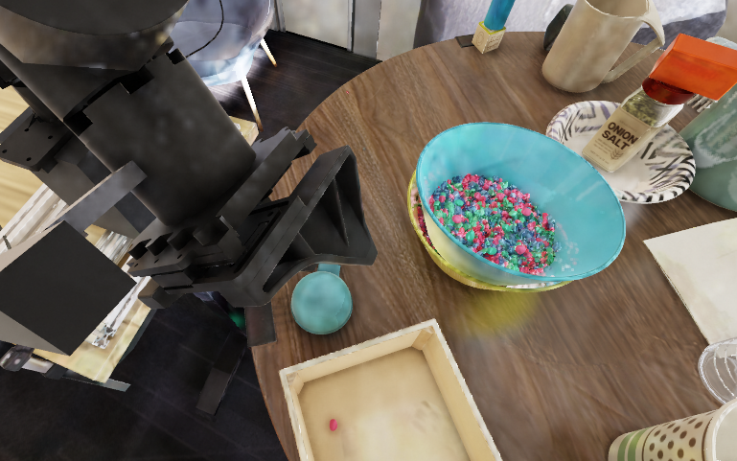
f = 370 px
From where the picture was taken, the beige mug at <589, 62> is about 51 cm away.
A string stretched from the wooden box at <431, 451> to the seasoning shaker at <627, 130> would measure 39 cm.
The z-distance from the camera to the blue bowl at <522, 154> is 40 cm.
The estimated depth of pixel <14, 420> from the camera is 111 cm.
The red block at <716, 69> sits 37 cm from the camera.
